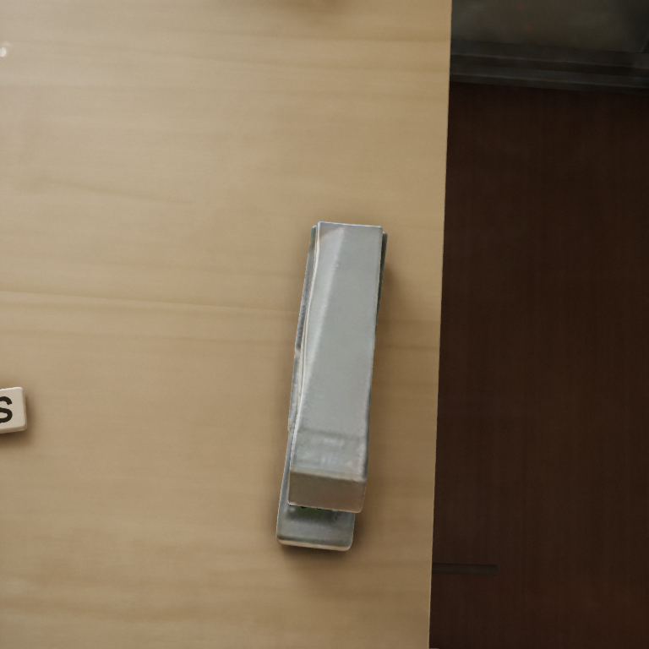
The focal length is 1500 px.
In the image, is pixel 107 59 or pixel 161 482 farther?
pixel 107 59

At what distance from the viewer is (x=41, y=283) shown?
666mm

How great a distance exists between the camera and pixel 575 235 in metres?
1.492

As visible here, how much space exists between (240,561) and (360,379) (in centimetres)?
9.6

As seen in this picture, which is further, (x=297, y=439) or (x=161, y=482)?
(x=161, y=482)

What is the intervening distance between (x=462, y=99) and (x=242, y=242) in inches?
35.47

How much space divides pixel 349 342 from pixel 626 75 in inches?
39.53

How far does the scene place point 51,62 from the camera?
0.702 m

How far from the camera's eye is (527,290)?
1470 millimetres

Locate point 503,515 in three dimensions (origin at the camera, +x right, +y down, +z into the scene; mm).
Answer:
(167, 179, 1395)

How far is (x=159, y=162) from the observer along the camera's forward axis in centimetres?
68.7

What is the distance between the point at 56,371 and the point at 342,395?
137 millimetres

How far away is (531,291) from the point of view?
147.0 centimetres

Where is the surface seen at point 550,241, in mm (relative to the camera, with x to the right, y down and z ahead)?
(225, -83, 1489)

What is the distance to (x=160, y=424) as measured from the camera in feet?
2.120

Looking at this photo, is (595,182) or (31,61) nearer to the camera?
(31,61)

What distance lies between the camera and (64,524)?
63.0 centimetres
